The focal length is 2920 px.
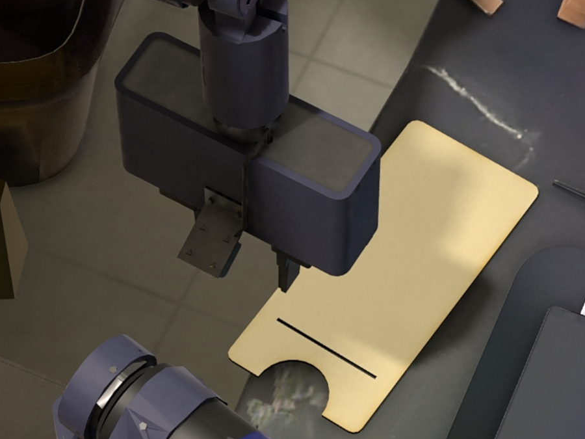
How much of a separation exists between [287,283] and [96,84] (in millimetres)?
1132

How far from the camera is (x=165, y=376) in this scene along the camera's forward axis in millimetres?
1318

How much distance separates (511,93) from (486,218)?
0.326 feet

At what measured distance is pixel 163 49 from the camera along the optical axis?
5.312 ft

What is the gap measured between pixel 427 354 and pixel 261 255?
932mm

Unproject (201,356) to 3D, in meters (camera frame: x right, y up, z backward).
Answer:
(-0.083, -0.124, -2.660)

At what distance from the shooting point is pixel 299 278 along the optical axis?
5.959ft

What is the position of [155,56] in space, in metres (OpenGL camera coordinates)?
(-0.076, 0.090, -1.617)

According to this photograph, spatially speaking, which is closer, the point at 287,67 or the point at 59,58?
the point at 287,67

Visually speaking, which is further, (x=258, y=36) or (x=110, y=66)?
(x=110, y=66)

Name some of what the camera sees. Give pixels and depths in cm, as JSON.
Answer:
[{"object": "pale yellow notched panel", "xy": [435, 221], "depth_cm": 183.8}]

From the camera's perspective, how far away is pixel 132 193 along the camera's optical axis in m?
2.752

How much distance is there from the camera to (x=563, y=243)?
183.4cm

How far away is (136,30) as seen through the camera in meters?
2.849

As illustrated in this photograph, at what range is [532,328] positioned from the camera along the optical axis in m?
1.781

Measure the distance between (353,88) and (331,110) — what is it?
0.034 meters

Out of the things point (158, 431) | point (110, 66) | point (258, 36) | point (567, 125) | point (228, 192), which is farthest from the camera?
point (110, 66)

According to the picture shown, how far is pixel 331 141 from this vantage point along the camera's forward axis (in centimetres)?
158.7
